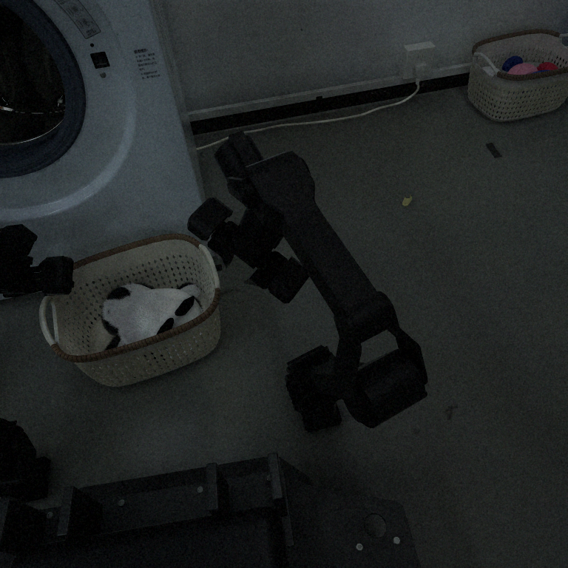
(1) The white basket at pixel 87,270 — depth? Tell me briefly.
Solution: The camera sees the white basket at pixel 87,270 at a depth of 87.0 cm.
(2) how far the white basket at pixel 87,270 from the spot at 546,251
Tell me briefly.
Solution: Going straight from the white basket at pixel 87,270 to the spot at 546,251 covers 97.3 cm.
(3) Estimate, in the real 3D scene, the distance from the spot at 467,161 to the spot at 280,285. Tell me briefly.
Solution: The distance of the spot at 467,161 from the spot at 280,285 is about 83.7 cm.
(4) Please report the distance between the lens and the spot at 467,161. Tell me briefly.
Solution: The spot at 467,161 has a depth from the camera of 122.3 cm.
